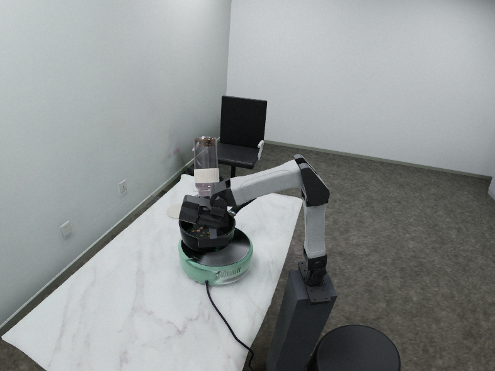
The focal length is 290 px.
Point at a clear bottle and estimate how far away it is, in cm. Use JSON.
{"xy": [201, 177], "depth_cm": 91.4}
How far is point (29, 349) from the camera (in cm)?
51.4
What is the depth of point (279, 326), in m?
1.013
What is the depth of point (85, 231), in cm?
182.0
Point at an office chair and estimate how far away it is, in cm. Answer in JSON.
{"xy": [246, 145], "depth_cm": 279.9}
